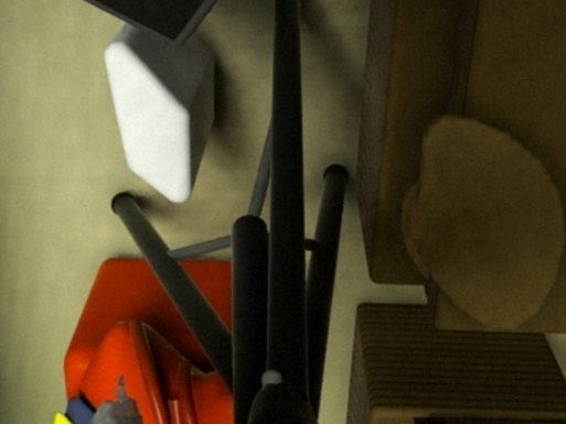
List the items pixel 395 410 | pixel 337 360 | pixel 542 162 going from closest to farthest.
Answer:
1. pixel 542 162
2. pixel 395 410
3. pixel 337 360

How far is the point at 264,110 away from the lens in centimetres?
38.1

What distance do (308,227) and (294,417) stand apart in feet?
0.750

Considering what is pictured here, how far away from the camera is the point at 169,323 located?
0.360 meters

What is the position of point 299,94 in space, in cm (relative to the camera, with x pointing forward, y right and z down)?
(28.2, 0.5, -3.9)

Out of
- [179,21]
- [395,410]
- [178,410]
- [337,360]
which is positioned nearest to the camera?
[179,21]

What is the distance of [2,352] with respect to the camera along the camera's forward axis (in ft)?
1.451

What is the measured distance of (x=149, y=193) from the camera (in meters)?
0.400

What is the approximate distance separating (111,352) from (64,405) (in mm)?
151

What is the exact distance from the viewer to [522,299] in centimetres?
28.1

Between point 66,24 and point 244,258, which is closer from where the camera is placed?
point 244,258

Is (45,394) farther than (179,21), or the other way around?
(45,394)

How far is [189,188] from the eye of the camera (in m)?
0.309

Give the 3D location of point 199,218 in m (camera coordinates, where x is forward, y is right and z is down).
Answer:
(0.406, -0.040, 0.003)

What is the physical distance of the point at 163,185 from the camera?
1.007ft

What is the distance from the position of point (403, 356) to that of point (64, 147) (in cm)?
18.2

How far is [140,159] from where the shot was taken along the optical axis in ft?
0.993

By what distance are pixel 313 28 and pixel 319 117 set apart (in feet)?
0.133

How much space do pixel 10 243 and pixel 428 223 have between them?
0.230 metres

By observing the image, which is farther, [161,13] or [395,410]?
[395,410]

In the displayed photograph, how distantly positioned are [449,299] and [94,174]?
185mm

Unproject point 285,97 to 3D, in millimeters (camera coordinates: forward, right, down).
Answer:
(277, 1, -37)

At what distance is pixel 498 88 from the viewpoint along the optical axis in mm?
257
